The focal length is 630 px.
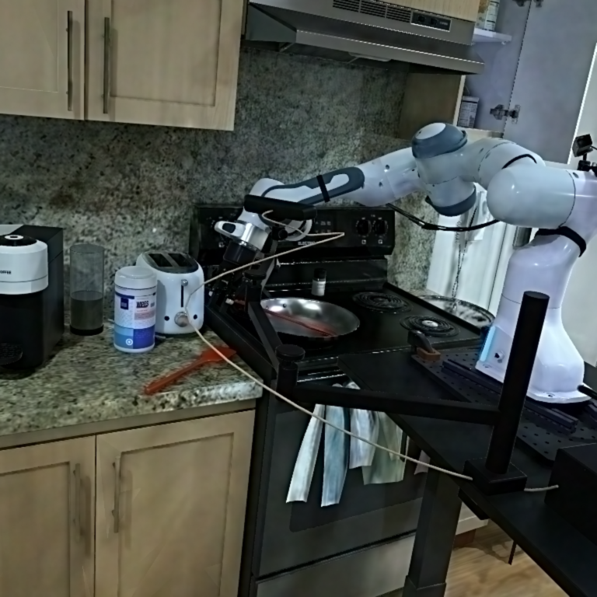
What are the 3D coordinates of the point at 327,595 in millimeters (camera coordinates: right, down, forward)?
(87, 890, 1890)

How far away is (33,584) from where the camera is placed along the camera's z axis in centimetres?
149.3

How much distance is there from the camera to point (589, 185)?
1.111 metres

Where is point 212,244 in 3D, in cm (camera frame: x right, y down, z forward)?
(-26.5, -16.6, 194.7)

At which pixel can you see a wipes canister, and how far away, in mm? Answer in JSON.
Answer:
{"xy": [133, 290], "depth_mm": 1595}

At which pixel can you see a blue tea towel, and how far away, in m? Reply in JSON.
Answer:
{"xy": [336, 449], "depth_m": 1.568}

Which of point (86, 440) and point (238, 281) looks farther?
point (238, 281)

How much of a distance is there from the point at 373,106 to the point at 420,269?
69.0 cm

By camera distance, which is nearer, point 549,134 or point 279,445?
point 279,445

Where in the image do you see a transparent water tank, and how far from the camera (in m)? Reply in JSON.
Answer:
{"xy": [85, 280], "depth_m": 1.678}

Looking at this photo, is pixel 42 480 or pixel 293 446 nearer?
pixel 42 480

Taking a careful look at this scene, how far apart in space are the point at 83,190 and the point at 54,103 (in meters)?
0.412

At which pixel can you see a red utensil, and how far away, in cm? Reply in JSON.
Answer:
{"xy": [153, 387], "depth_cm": 145.0}

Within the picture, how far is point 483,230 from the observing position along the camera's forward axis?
2.549 meters

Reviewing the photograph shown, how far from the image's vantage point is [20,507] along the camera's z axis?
141.6 cm

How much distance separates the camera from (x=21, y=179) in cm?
171.5

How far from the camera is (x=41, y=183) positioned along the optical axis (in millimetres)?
1744

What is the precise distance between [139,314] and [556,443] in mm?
1034

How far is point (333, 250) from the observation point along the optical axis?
2177 mm

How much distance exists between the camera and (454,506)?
146.0 centimetres

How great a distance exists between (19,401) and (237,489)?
2.044 feet
